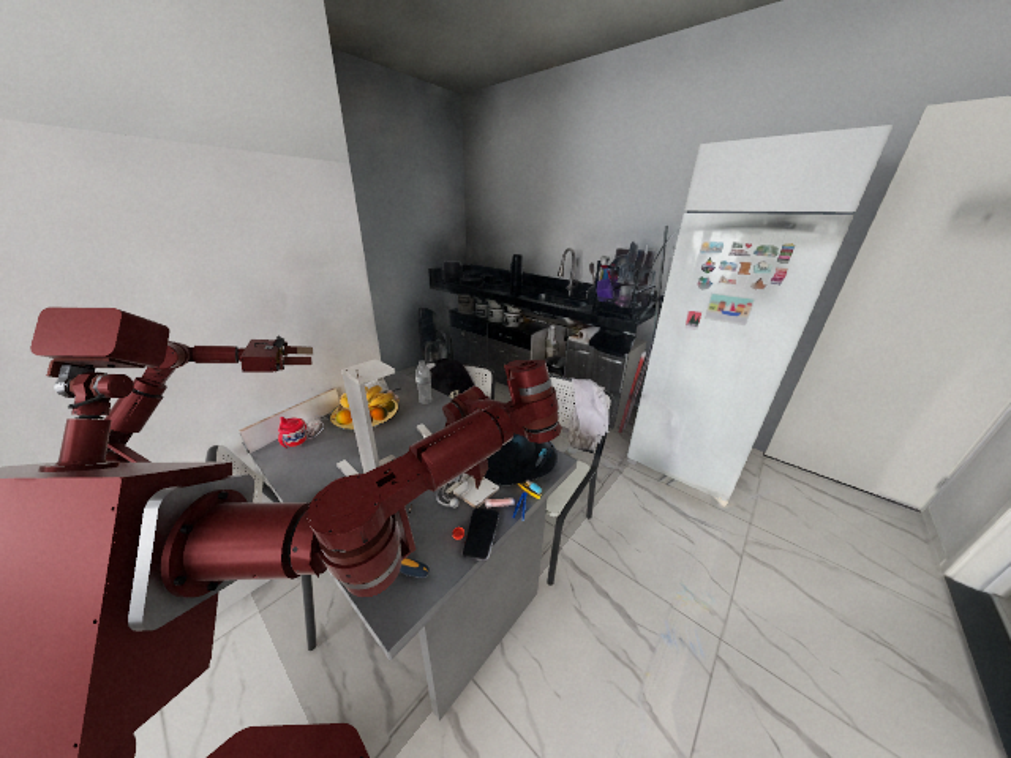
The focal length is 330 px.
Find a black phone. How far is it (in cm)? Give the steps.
Position in the image: (487, 525)
Edges: (474, 560), (487, 508)
Size in the image = √((487 - 474)² + (560 - 508)²) = 54 px
True size ≈ 16.1 cm
Distance from the camera = focal length · true size / size in the image = 330 · 16.1 / 54 = 98.4 cm
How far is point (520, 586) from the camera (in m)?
1.346
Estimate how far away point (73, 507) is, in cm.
36.7
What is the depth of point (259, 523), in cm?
41.5
